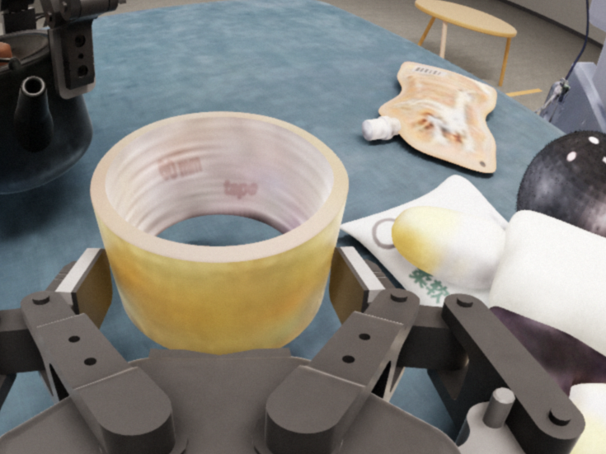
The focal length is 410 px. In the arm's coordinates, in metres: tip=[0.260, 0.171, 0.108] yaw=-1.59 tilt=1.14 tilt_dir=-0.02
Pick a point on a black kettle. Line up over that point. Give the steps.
Black kettle: at (6, 111)
Spot straight below the gripper: (221, 331)
Gap right in the image ≈ -0.105 m
Gap up in the image ≈ 0.066 m
Image right, in the arm's axes = (cos(yaw), sin(yaw)) = (cos(-1.59), sin(-1.59)) = (-0.019, -1.000)
Image up, in the arm's axes = (-sin(yaw), cos(yaw)) = (1.000, -0.019)
Move = gap right × image right + gap up × image up = -0.105 × (-0.019, -1.000) + 0.066 × (1.000, -0.019) = (0.068, 0.104) m
Goal = tip + move = (0.260, 0.171) + (0.068, 0.104) = (0.328, 0.275) m
Distance to move = √(0.068² + 0.104²) = 0.124 m
Lined up before moving (within 0.02 m)? 0.124 ≥ 0.02, so no
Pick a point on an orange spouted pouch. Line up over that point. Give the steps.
Orange spouted pouch: at (458, 131)
Spot straight below the gripper: (221, 331)
Gap right in the image ≈ 0.192 m
Gap up in the image ≈ 0.159 m
Image right, in the arm's axes = (cos(yaw), sin(yaw)) = (cos(-1.59), sin(-1.59)) = (-0.019, -1.000)
Image up, in the arm's axes = (-sin(yaw), cos(yaw)) = (1.000, -0.019)
Move = gap right × image right + gap up × image up = 0.192 × (-0.019, -1.000) + 0.159 × (1.000, -0.019) = (0.155, -0.195) m
Goal = tip + move = (0.260, 0.171) + (0.155, -0.195) = (0.415, -0.024) m
Distance to move = √(0.155² + (-0.195)²) = 0.249 m
Lined up before moving (within 0.02 m)? 0.249 ≥ 0.02, so no
